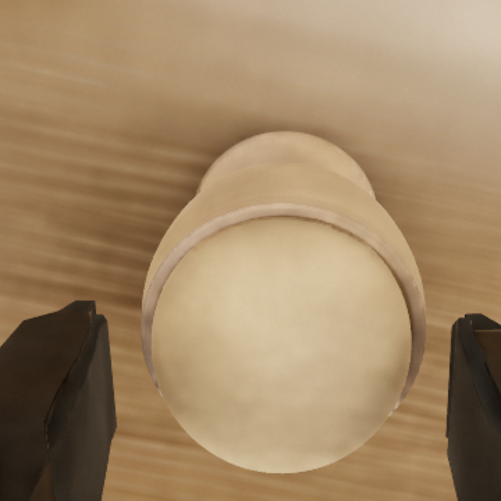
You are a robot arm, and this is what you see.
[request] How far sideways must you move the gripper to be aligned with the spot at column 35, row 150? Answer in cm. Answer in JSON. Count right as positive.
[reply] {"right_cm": -5.4}
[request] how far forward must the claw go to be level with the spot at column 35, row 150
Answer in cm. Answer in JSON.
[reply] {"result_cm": 6.6}
